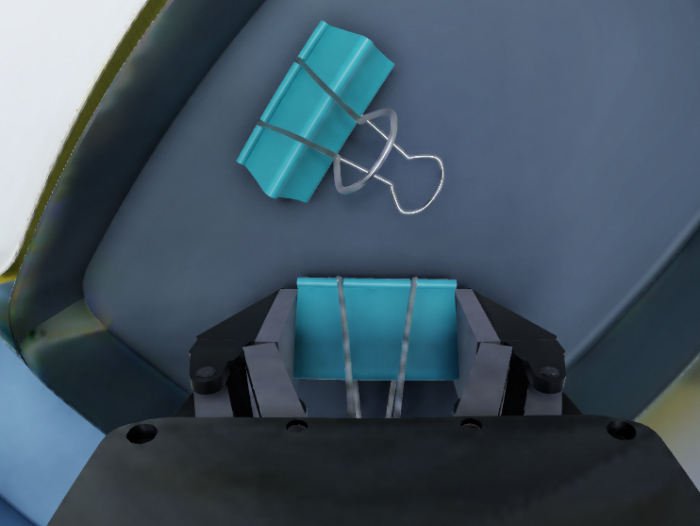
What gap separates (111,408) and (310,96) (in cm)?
12.4

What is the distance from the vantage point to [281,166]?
4.87 inches

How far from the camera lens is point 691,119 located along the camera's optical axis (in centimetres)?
13.0

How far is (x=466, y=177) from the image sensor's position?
14.3 cm

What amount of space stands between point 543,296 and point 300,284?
0.282 feet

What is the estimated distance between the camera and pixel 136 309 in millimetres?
163

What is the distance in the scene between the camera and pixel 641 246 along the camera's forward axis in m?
0.146

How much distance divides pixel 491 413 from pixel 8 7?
21.2 cm

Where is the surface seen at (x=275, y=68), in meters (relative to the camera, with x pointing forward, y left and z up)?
(0.134, 0.024, 0.061)

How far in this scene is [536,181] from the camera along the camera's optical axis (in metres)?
0.142

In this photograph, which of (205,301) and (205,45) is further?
(205,301)

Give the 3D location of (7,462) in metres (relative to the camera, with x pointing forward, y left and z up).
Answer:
(0.200, 0.204, -0.115)

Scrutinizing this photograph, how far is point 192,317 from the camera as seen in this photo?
0.162 metres

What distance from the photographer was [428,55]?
13.1 cm

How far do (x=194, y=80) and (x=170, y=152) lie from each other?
0.026 metres

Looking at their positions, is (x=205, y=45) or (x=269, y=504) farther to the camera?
(x=205, y=45)

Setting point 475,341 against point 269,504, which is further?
point 475,341
